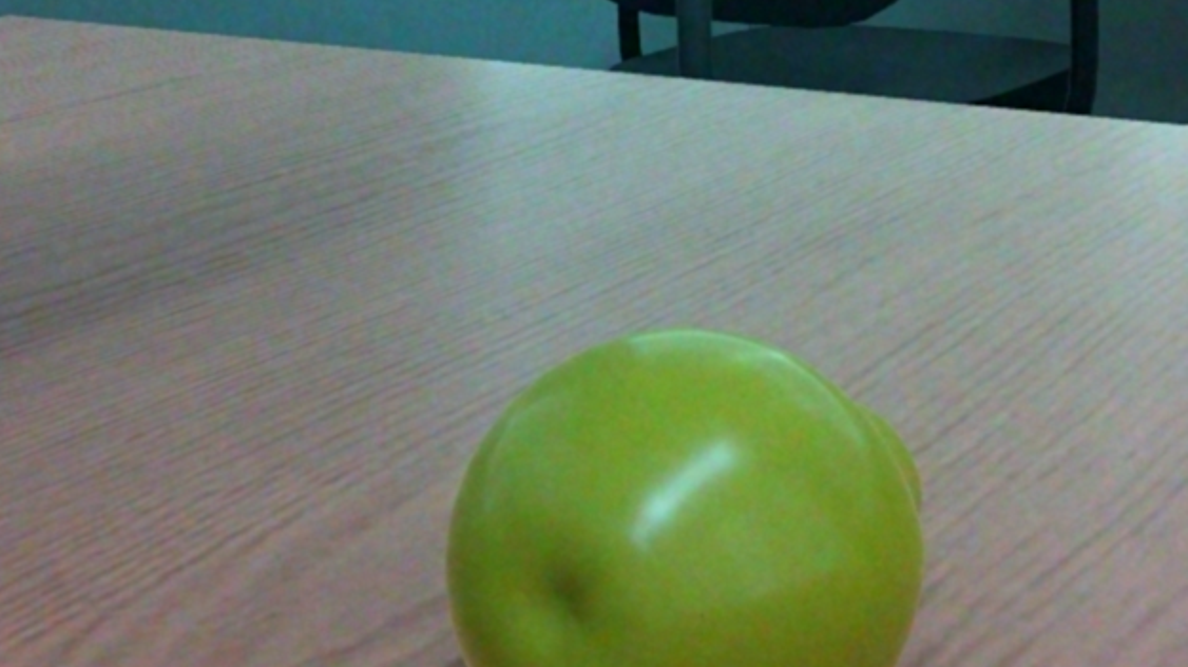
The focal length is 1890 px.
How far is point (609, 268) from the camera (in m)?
0.52
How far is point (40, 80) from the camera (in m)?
0.85
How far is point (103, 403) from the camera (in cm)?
43.6
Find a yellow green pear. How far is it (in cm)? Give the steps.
Pixel: (671, 460)
Edge pixels: (446, 535), (923, 535)
Size in pixels = 923 - 446 = 477 px
Physical size ≈ 6.4 cm
Depth = focal length · physical size / size in pixels = 1890 · 6.4 / 477 = 25.4 cm
